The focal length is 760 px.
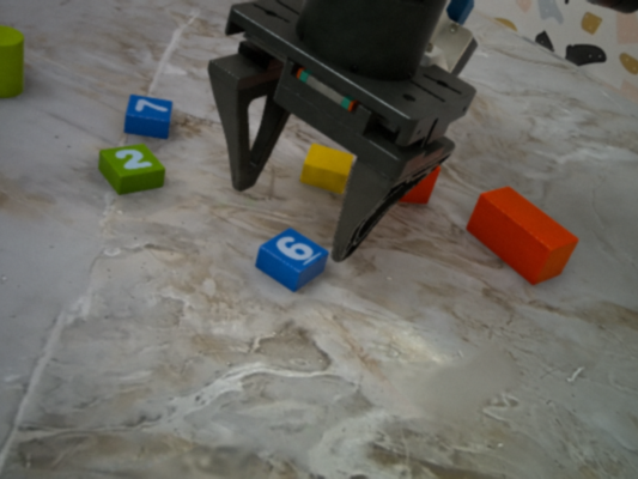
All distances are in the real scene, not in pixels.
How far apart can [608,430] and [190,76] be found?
14.82 inches

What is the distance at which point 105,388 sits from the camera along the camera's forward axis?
0.323 m

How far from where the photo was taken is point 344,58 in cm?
31.3

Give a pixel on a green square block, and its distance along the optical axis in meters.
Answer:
(123, 163), 0.434 meters

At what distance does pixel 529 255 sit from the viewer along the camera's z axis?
0.452 m

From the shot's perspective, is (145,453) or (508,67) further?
(508,67)

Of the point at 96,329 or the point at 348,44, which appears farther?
the point at 96,329

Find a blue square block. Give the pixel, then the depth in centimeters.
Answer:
(281, 265), 39.7 centimeters

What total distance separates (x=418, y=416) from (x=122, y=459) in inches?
5.27

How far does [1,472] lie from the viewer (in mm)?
281

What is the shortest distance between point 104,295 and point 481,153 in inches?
12.75

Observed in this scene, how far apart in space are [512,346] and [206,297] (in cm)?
16.4

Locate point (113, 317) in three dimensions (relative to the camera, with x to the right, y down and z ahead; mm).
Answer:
(-96, 37, 356)

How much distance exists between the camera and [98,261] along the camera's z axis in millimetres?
385

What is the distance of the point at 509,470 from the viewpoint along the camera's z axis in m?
0.339

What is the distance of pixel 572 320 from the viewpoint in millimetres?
438

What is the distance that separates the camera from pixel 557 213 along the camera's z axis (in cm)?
53.3

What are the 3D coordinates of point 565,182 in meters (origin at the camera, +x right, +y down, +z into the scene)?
(0.185, -0.043, 0.574)

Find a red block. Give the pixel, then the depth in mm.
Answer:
(536, 244), 446 mm

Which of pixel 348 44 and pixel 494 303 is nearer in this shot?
pixel 348 44

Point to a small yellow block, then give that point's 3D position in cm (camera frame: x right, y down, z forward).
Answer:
(319,165), at (0.0, -4.6, 48.0)
